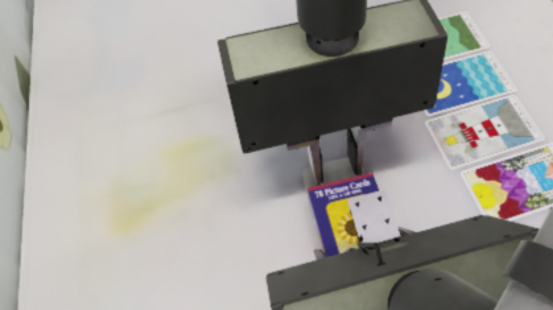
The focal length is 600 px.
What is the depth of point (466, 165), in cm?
56.0
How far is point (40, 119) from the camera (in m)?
0.603
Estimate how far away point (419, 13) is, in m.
0.433
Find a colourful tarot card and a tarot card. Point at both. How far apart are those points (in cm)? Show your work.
Colourful tarot card: pixel (495, 128), depth ≈ 58.4 cm
Tarot card: pixel (455, 81), depth ≈ 62.2 cm
Difference in the image plane ≈ 5.5 cm
Depth difference = 62.2 − 58.4 = 3.8 cm
Total distance = √(difference in the image plane² + depth difference²) = √(5.5² + 3.8²) = 6.7 cm
